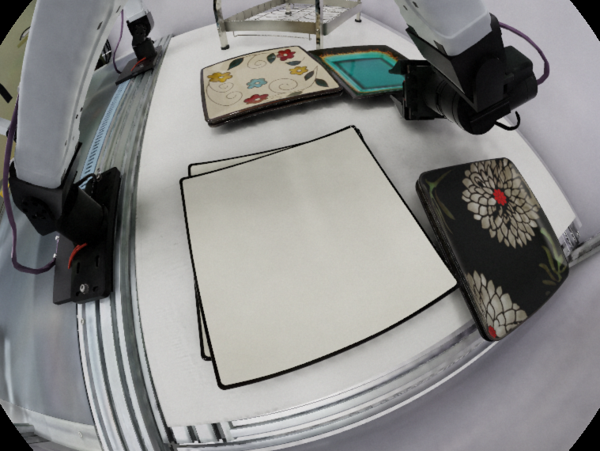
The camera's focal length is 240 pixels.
Question: How far apart are the black square plate located at column 485, row 256 and the beige square plate located at column 262, row 82 in real space, point to point?
(1) 120.0 cm
(2) 40.8 cm
(3) 69.9 cm
Answer: 2

Question: camera to the black square plate located at column 485, row 256 distance pls
(1) 37.9 cm
(2) 11.2 cm
(3) 20.6 cm
Answer: 3

Question: Is it the case that the beige square plate located at column 262, row 82 lies farther from the camera than the white square plate located at column 322, row 216?
(1) Yes
(2) No
Answer: 1

Question: How far does point column 345, row 75 lie from the point of view of this shot?
(1) 21.4 cm
(2) 37.3 cm
Answer: 2

Question: What is the distance between the camera and the silver metal dish rack located at column 273, row 24?
(1) 19.5 cm
(2) 41.1 cm
(3) 28.3 cm
Answer: 2

Question: Depth-wise, which is further back, point column 499, row 326 or point column 38, row 168?
(1) point column 38, row 168
(2) point column 499, row 326
Answer: 2

